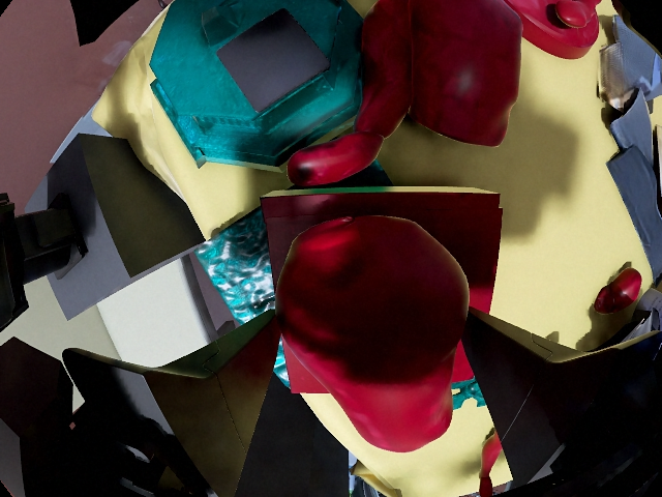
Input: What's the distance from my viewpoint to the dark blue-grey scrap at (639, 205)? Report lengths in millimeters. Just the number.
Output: 143
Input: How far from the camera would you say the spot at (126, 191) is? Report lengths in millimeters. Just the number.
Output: 209
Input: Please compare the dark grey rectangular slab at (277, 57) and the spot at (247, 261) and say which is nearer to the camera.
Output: dark grey rectangular slab at (277, 57)
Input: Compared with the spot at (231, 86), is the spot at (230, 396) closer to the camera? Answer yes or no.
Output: Yes.
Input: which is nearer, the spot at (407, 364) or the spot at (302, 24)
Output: spot at (407, 364)
